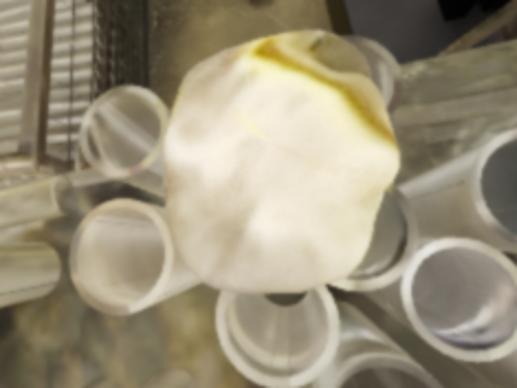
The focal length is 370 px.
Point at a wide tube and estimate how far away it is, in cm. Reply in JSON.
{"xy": [511, 179], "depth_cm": 19.6}
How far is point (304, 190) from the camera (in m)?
0.151
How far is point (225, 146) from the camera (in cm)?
16.9
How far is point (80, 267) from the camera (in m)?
0.181
